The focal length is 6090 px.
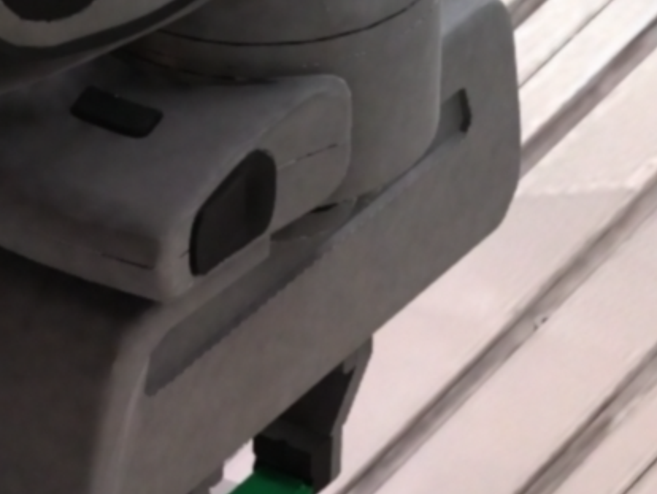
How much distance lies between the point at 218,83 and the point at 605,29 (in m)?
0.420

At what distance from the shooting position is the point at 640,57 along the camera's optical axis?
1807mm

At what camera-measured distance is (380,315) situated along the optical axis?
150.0cm

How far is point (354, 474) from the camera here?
1608mm

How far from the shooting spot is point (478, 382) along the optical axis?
1.665 m

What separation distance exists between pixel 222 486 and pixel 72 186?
236 mm

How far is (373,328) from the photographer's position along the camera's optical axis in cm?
150.1

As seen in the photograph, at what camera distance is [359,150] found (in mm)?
1412

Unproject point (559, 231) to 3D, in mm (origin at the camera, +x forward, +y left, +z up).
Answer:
(1707, -65, 4)

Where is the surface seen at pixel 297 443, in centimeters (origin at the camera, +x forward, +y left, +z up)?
(151.7, 0.8, -4.9)

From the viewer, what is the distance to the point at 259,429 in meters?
1.466

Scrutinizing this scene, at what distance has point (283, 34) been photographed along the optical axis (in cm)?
138.8

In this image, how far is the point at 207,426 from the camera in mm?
1440

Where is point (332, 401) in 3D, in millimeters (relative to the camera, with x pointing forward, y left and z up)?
(1519, -1, -38)
